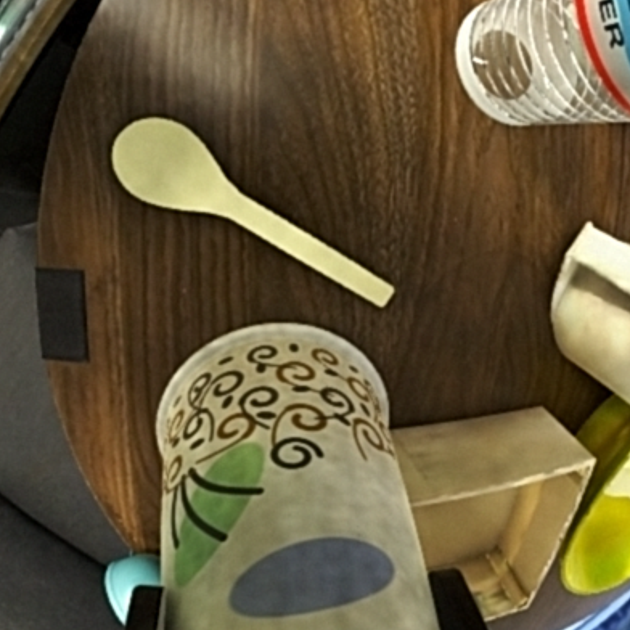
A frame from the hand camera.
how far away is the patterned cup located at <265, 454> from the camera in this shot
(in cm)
approximately 10.6 centimetres
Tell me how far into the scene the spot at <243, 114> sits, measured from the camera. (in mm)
approximately 192 millimetres
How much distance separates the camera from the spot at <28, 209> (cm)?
approximately 109.6 centimetres
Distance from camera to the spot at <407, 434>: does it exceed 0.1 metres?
yes
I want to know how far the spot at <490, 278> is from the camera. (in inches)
approximately 9.3 inches
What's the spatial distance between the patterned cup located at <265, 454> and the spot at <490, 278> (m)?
approximately 0.175 metres
